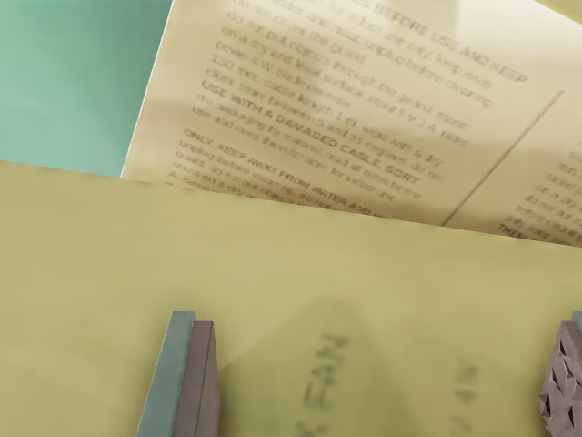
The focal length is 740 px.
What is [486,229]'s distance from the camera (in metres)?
0.192

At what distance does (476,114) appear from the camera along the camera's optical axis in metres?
0.166

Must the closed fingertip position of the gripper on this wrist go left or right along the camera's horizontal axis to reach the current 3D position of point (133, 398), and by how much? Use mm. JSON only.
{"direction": "left", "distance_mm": 41}

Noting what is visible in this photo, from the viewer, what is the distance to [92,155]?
0.336m

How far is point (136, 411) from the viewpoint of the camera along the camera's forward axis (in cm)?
12.1

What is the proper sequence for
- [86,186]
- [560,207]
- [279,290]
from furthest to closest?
[560,207] → [86,186] → [279,290]

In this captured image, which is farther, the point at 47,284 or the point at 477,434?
the point at 47,284

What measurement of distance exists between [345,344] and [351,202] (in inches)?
2.78

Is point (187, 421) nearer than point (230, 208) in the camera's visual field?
Yes

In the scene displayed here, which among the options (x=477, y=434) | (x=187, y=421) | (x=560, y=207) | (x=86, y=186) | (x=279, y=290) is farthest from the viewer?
(x=560, y=207)

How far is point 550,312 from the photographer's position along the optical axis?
134mm

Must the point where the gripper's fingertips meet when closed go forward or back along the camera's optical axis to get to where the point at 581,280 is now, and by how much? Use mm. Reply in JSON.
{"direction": "forward", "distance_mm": 23}

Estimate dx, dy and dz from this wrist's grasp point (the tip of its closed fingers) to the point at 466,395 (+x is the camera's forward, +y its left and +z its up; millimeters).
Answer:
(6, -15, -6)

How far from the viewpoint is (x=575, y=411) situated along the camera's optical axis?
0.105 meters

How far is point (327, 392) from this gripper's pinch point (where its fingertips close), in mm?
12

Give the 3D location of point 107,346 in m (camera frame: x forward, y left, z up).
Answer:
(0.130, 0.032, -0.023)

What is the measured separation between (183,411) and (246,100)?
9.7cm

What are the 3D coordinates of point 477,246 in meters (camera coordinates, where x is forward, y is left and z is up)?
(0.146, -0.037, -0.006)

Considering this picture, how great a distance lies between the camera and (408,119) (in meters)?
0.171

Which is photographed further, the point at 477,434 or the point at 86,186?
the point at 86,186

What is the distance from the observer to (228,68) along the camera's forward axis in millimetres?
171

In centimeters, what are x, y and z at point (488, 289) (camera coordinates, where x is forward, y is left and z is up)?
(13.8, -3.7, -1.3)

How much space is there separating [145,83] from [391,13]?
167 millimetres

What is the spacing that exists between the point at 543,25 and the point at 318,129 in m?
0.057

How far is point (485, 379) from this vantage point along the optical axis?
12.5cm

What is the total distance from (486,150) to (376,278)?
0.052 m
